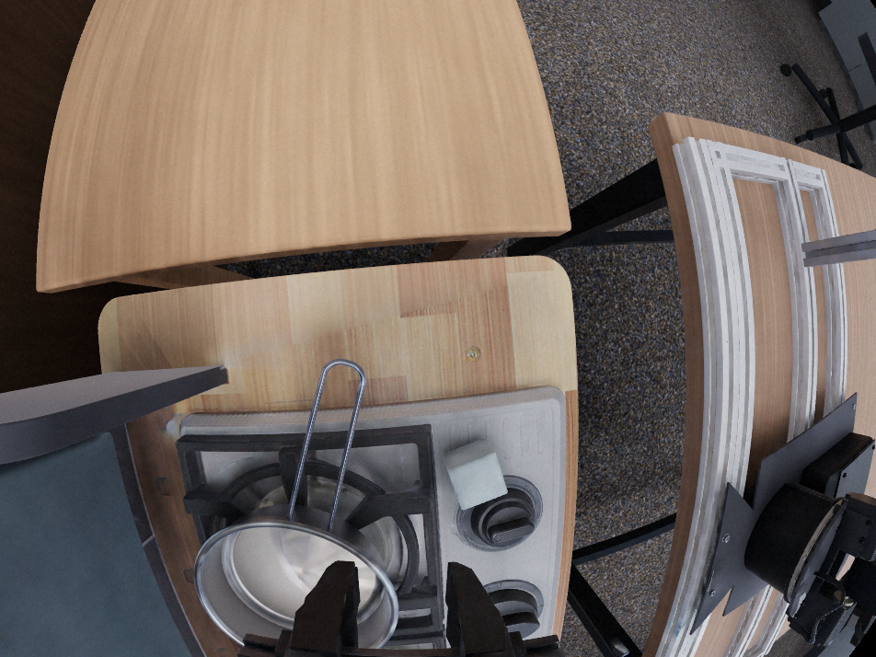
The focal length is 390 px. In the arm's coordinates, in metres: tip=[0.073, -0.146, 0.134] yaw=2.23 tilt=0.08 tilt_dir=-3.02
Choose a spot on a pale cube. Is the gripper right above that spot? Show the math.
Pale cube: pixel (478, 473)
Going straight down, the gripper lands at: (398, 523)
Error right in the image ~ 0.037 m
Error up in the image ~ 0.031 m
Image right, in the arm's axes = (cos(yaw), sin(yaw)) = (cos(2.23), sin(2.23)) = (-0.612, 0.790)
Image up, in the arm's axes = (-sin(yaw), cos(yaw)) = (-0.790, -0.612)
Move = error right * image right + error up * image up = 0.037 * (-0.612, 0.790) + 0.031 * (-0.790, -0.612) = (-0.047, 0.010) m
Goal = tip + move = (0.073, -0.146) + (-0.047, 0.010) = (0.026, -0.136) m
Distance to move = sqrt((-0.047)**2 + 0.010**2) = 0.048 m
Lined up (within 0.02 m)? 0.048 >= 0.02, so no
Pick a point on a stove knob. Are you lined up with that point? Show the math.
Stove knob: pixel (515, 521)
Going straight down, the gripper lands at: (398, 523)
Error right in the image ~ 0.060 m
Error up in the image ~ -0.002 m
Image right, in the arm's axes = (cos(yaw), sin(yaw)) = (cos(2.23), sin(2.23)) = (-0.612, 0.790)
Image up, in the arm's axes = (-sin(yaw), cos(yaw)) = (-0.790, -0.612)
Move = error right * image right + error up * image up = 0.060 * (-0.612, 0.790) + (-0.002) * (-0.790, -0.612) = (-0.035, 0.049) m
Goal = tip + move = (0.073, -0.146) + (-0.035, 0.049) = (0.038, -0.097) m
Distance to move = sqrt((-0.035)**2 + 0.049**2) = 0.060 m
Lined up (within 0.02 m)? 0.060 >= 0.02, so no
